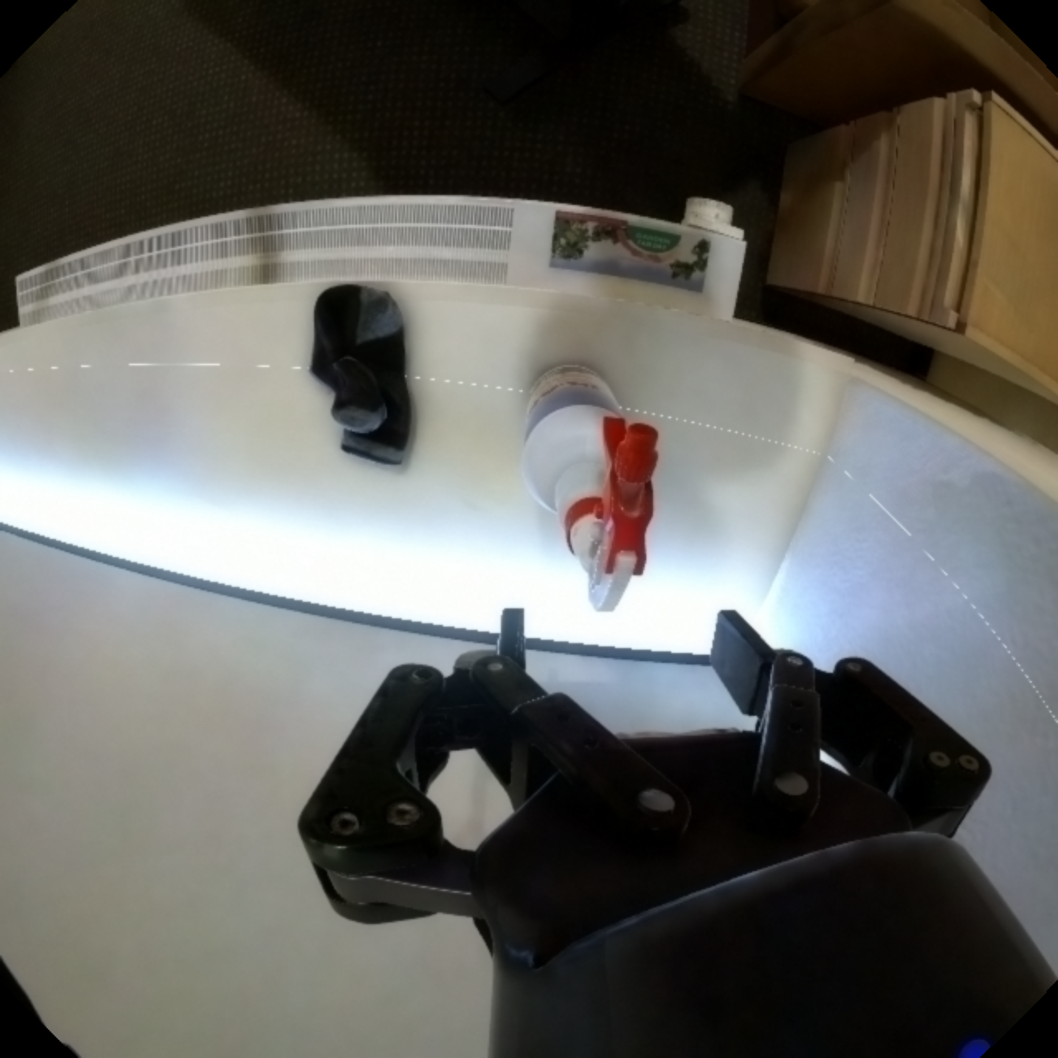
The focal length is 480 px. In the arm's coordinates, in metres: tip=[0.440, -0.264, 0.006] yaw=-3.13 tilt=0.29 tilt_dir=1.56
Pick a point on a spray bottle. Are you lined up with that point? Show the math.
Spray bottle: at (548, 465)
Where the gripper would land: (613, 586)
Error right in the picture ≈ -0.023 m
Error up in the picture ≈ -0.013 m, ignoring height (the point only appears above the landing spot because of the viewpoint)
Picture right, in the arm's axes = (cos(yaw), sin(yaw)) = (cos(-3.13), sin(-3.13)) = (-1.000, -0.012)
Picture up, in the arm's axes = (-sin(yaw), cos(yaw)) = (0.012, -1.000)
Move = error right × picture right + error up × picture up = -0.023 × (-1.000, -0.012) + (-0.013) × (0.012, -1.000) = (0.023, 0.013) m
Goal = tip + move = (0.440, -0.264) + (0.023, 0.013) = (0.463, -0.251) m
Distance to move = √(0.023² + 0.013²) = 0.026 m
Lined up (within 0.02 m)? 0.026 ≥ 0.02, so no
